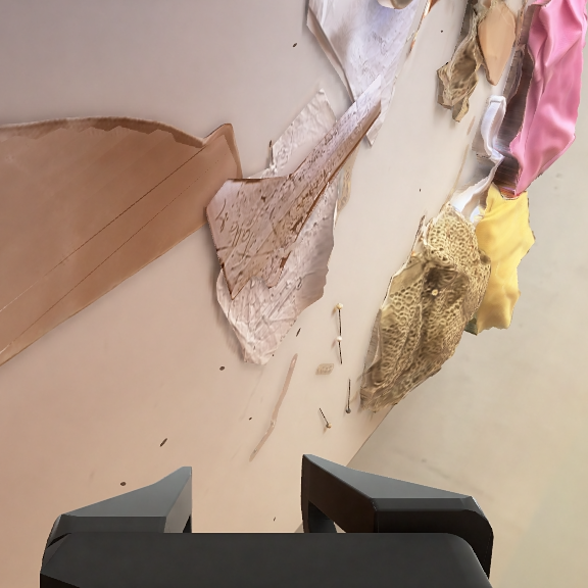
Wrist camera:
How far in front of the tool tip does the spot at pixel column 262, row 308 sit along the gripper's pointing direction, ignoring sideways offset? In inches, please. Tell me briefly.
Close to 15.7 in.
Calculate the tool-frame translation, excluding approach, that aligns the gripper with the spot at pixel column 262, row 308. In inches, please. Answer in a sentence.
Move the gripper 1.2 in right and 3.1 in down.
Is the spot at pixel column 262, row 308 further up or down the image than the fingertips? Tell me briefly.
In the image, the spot at pixel column 262, row 308 appears further up.
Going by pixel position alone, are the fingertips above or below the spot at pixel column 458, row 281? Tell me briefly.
The fingertips appear below the spot at pixel column 458, row 281 in the picture.
